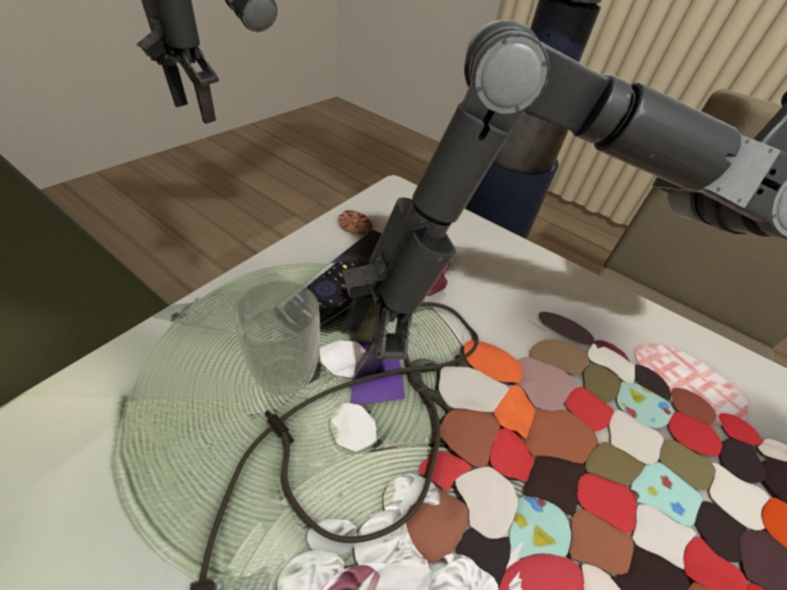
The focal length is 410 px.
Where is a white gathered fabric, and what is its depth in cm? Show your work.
Position in the image: (408, 492)
Edge pixels: (385, 492), (421, 492)
Apparent size = 421 - 385 = 36 px
Actual size ≈ 3.6 cm
Distance = focal length · actual size / apparent size = 410 · 3.6 / 36 = 41.0 cm
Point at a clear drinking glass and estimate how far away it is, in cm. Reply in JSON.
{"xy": [273, 359], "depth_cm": 40.2}
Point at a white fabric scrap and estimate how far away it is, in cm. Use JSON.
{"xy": [337, 354], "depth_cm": 50.4}
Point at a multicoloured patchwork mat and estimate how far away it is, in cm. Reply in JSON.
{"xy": [681, 499], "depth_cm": 43.0}
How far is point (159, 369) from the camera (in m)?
0.471
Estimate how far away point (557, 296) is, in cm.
63.9
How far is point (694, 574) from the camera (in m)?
0.375
